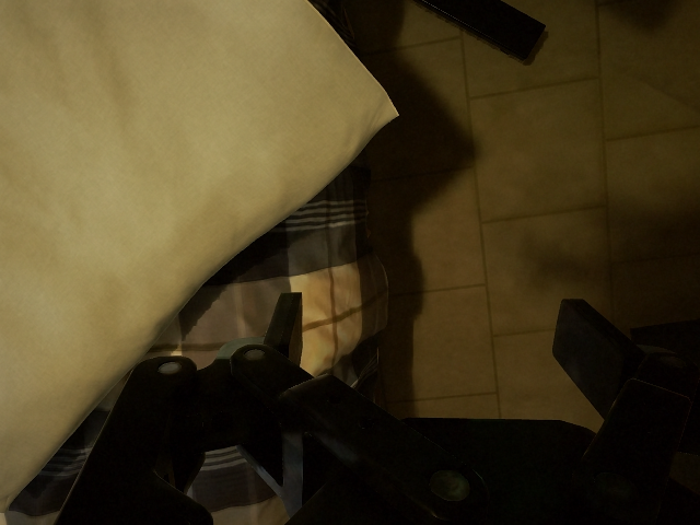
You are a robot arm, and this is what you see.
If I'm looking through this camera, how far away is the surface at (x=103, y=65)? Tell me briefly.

Somewhere near 455 millimetres.

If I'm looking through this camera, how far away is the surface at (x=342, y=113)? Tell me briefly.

Somewhere near 475 millimetres.

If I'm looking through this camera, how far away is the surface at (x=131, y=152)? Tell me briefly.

Somewhere near 465 millimetres.

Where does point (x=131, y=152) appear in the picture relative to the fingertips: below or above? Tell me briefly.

In the picture, point (x=131, y=152) is above the fingertips.

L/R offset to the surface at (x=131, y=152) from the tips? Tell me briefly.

235 millimetres left, more or less.

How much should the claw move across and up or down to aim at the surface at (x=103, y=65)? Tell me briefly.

The move is 257 millimetres left and 92 millimetres up.

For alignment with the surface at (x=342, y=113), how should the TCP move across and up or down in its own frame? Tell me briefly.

The gripper should go 31 millimetres left and 48 millimetres up.

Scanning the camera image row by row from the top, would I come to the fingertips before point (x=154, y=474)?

Yes.

